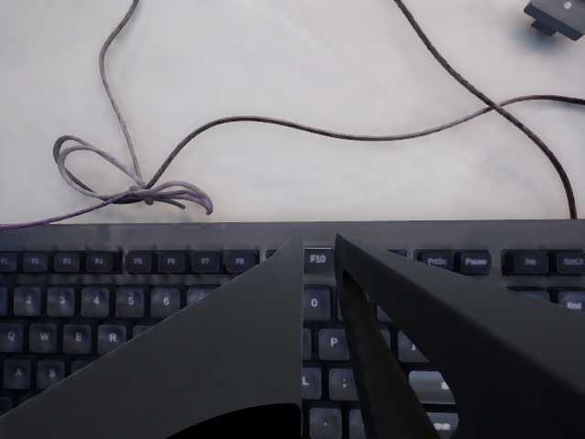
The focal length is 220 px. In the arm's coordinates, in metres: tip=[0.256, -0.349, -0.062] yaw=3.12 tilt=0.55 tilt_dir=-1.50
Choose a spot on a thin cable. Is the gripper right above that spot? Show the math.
Thin cable: pixel (204, 198)
Spot straight below the gripper: (314, 244)
Offset right in the image ~ -0.056 m
Offset up in the image ~ 0.023 m
Image right, in the arm's axes = (cos(yaw), sin(yaw)) = (cos(3.12), sin(3.12)) = (-1.000, 0.022)
Image up, in the arm's axes = (-sin(yaw), cos(yaw)) = (-0.022, -1.000)
Move = offset right * image right + offset up * image up = -0.056 * (-1.000, 0.022) + 0.023 * (-0.022, -1.000) = (0.055, -0.024) m
Goal = tip + move = (0.256, -0.349) + (0.055, -0.024) = (0.311, -0.373) m
Length of the move = sqrt(0.055**2 + (-0.024)**2) = 0.060 m
Lined up (within 0.02 m)? 0.060 >= 0.02, so no
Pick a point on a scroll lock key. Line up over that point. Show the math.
Scroll lock key: pixel (567, 262)
Spot straight below the gripper: (314, 244)
Offset right in the image ~ 0.117 m
Offset up in the image ~ -0.008 m
Image right, in the arm's axes = (cos(yaw), sin(yaw)) = (cos(3.12), sin(3.12)) = (-1.000, 0.022)
Image up, in the arm's axes = (-sin(yaw), cos(yaw)) = (-0.022, -1.000)
Move = offset right * image right + offset up * image up = 0.117 * (-1.000, 0.022) + (-0.008) * (-0.022, -1.000) = (-0.117, 0.011) m
Goal = tip + move = (0.256, -0.349) + (-0.117, 0.011) = (0.139, -0.338) m
Length of the move = sqrt((-0.117)**2 + 0.011**2) = 0.118 m
Lined up before moving (within 0.02 m)? 0.118 >= 0.02, so no
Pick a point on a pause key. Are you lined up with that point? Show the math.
Pause key: pixel (466, 265)
Spot straight below the gripper: (314, 244)
Offset right in the image ~ 0.072 m
Offset up in the image ~ -0.010 m
Image right, in the arm's axes = (cos(yaw), sin(yaw)) = (cos(3.12), sin(3.12)) = (-1.000, 0.022)
Image up, in the arm's axes = (-sin(yaw), cos(yaw)) = (-0.022, -1.000)
Move = offset right * image right + offset up * image up = 0.072 * (-1.000, 0.022) + (-0.010) * (-0.022, -1.000) = (-0.072, 0.012) m
Goal = tip + move = (0.256, -0.349) + (-0.072, 0.012) = (0.184, -0.337) m
Length of the move = sqrt((-0.072)**2 + 0.012**2) = 0.073 m
Lined up (within 0.02 m)? 0.073 >= 0.02, so no
